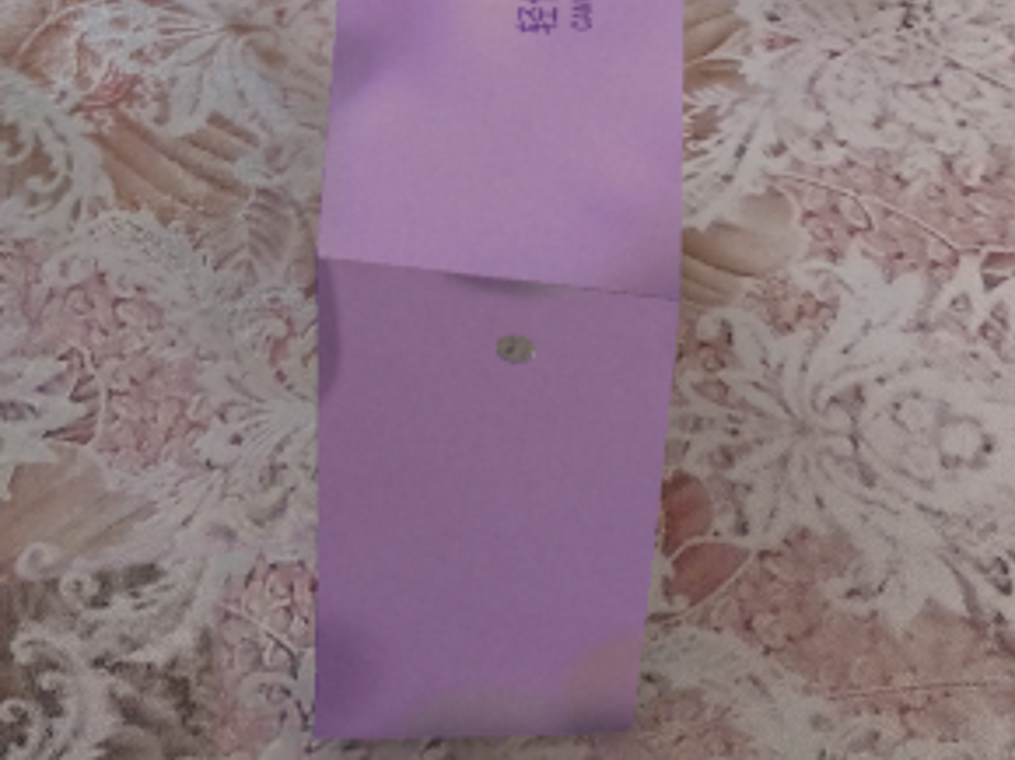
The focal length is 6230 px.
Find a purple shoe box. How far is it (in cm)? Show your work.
Position in the image: (446, 5)
Endpoints: (318, 225), (681, 230)
Span in the image = √((681 - 318)² + (230 - 225)²) = 363 px
True span ≈ 12.5 cm
Distance from the camera = focal length × true span / span in the image = 6230 × 12.5 / 363 = 214.5 cm
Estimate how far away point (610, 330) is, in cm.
215.7
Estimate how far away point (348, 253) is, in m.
2.14
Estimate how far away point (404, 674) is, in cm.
227.3
